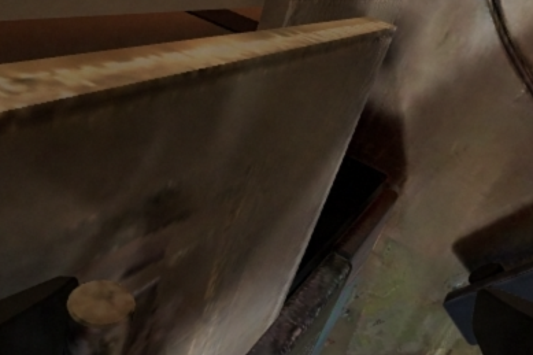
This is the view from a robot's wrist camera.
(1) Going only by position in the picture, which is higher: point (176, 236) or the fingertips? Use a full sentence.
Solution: Point (176, 236) is higher in the picture.
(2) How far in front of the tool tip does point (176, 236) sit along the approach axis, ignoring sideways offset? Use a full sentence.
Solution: The remaining forward travel before the fingers are even with point (176, 236) is 5.3 cm.
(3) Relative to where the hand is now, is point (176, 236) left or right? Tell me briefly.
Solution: To reach point (176, 236), the hand has to go left.
